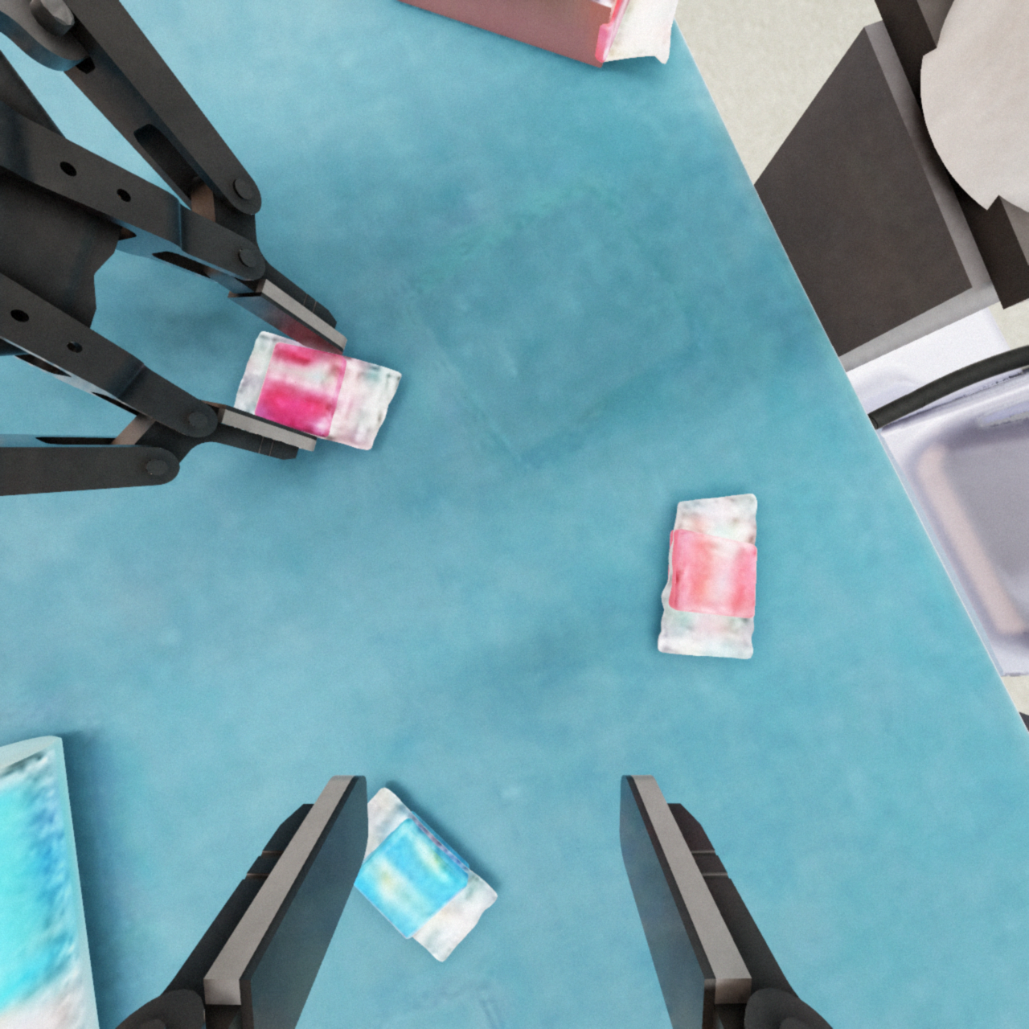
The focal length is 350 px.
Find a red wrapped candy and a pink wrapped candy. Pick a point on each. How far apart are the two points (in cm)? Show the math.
Red wrapped candy: at (722, 610), depth ≈ 15.3 cm
Pink wrapped candy: at (361, 403), depth ≈ 16.2 cm
Difference in the image plane ≈ 18.5 cm
Depth difference = 16.2 - 15.3 = 0.9 cm
Distance = √(difference in the image plane² + depth difference²) = √(18.5² + 0.9²) = 18.5 cm
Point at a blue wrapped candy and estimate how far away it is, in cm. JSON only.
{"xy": [441, 899], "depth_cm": 15.0}
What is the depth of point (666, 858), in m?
0.065
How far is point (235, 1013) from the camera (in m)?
0.049
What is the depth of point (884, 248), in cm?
19.7
